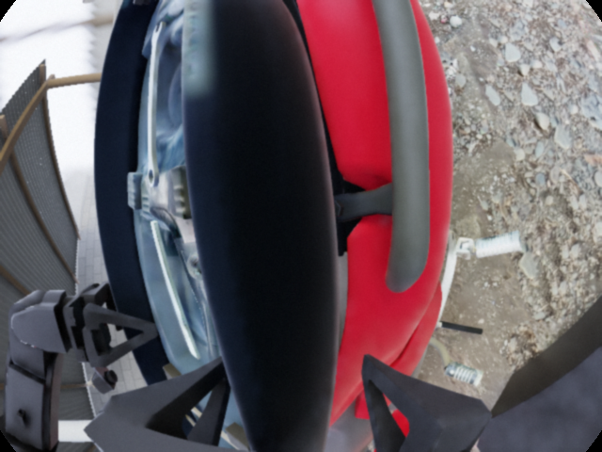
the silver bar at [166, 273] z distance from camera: 17.7 centimeters.
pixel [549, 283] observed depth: 38.0 centimeters.
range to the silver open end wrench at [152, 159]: 15.3 centimeters.
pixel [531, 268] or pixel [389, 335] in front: Pixel [389, 335].
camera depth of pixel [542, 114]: 35.7 centimeters.
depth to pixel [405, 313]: 20.2 centimeters.
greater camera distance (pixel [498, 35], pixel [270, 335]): Pixel [498, 35].
